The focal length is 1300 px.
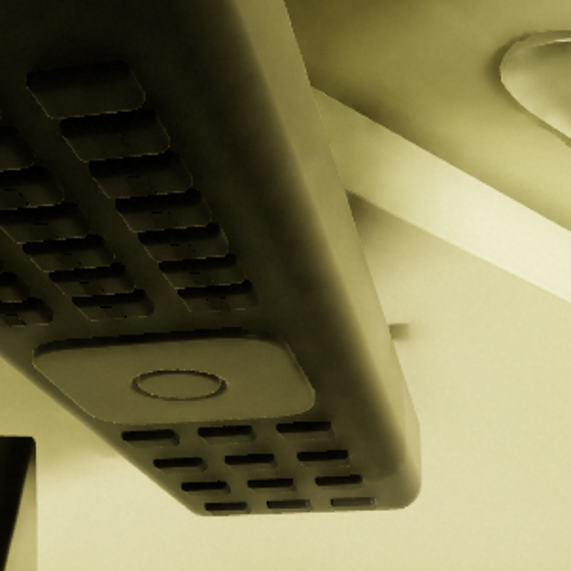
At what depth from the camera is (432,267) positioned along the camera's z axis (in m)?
0.198

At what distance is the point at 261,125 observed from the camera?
11.7 cm

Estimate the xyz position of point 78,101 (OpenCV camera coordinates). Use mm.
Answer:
(-17, -15, 105)

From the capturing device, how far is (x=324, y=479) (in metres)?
0.232

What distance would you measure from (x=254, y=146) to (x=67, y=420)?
16.9 cm

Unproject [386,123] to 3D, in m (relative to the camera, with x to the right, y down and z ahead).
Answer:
(0.014, -0.023, 0.187)

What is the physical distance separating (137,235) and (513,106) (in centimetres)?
7.1

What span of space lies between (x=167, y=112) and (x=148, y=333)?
0.055 metres

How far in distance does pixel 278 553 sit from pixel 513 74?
0.274 metres

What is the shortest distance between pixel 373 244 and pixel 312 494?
0.072m

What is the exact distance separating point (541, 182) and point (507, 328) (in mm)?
29

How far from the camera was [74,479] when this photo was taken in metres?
0.326

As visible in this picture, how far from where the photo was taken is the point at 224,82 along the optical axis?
108mm

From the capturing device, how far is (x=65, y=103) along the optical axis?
0.105 meters

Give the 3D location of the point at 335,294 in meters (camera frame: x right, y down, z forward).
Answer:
(0.006, 0.001, 0.157)

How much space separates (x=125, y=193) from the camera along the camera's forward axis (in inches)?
4.74

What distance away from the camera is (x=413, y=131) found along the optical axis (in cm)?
18.9

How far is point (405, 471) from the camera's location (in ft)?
0.782
